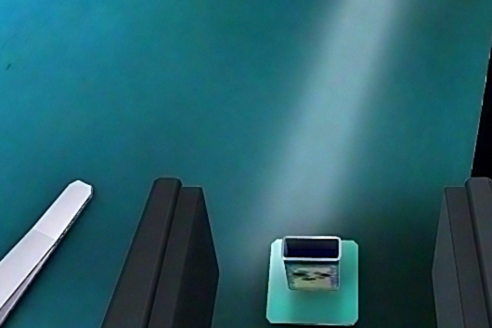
gripper has to go left to reach the spot at (51, 200)?
Yes.
From the fingertips, how far forward (along the gripper axis) is the spot at (51, 200) in m? Roughly is fine. Number only.
0.06
